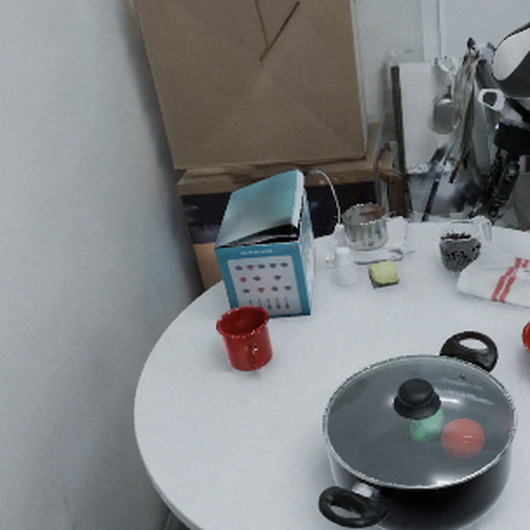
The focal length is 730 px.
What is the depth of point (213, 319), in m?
1.40
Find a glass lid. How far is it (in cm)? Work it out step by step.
Location: (405, 426)
Endpoints: (322, 421), (517, 421)
Size in pixels = 517 - 322 = 195 px
Real size ≈ 24.6 cm
Distance = focal length · real size / size in pixels = 730 · 24.6 / 195 = 92.1 cm
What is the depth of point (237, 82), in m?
1.81
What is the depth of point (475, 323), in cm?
126.6
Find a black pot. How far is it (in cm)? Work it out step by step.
Location: (412, 504)
Endpoints: (324, 491), (505, 489)
Size in pixels = √((505 - 324)² + (491 - 489)²) = 181 px
Real size ≈ 22.7 cm
Distance = focal length · real size / size in pixels = 730 · 22.7 / 181 = 91.6 cm
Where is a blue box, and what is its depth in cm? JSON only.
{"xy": [260, 213], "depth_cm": 132.7}
